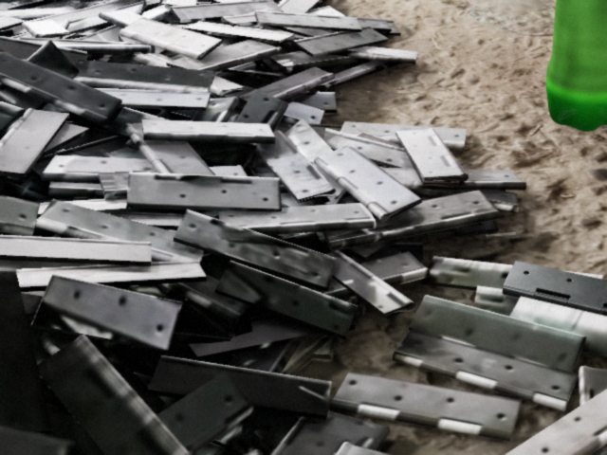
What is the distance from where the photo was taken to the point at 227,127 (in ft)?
2.775

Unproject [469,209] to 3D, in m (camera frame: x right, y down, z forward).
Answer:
(0.136, -0.014, 0.760)

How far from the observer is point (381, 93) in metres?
1.014

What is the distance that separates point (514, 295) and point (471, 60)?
0.446 metres

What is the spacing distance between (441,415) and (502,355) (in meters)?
0.075

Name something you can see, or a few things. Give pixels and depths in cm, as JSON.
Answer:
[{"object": "loose hinge", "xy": [379, 405], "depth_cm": 61.9}]

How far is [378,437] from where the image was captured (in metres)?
0.593

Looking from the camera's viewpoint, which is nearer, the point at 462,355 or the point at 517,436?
the point at 517,436

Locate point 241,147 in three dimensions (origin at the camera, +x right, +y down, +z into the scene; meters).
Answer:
(-0.056, -0.072, 0.835)

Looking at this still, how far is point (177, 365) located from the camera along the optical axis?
1.994 feet

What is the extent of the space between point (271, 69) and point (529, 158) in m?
0.313

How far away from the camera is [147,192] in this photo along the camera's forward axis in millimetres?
732

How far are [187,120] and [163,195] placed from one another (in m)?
0.171

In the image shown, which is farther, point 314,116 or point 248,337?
point 314,116

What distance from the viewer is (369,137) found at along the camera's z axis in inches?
35.19

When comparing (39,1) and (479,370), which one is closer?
(479,370)

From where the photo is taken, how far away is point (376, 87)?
3.366 feet

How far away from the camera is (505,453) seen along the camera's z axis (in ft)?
1.923
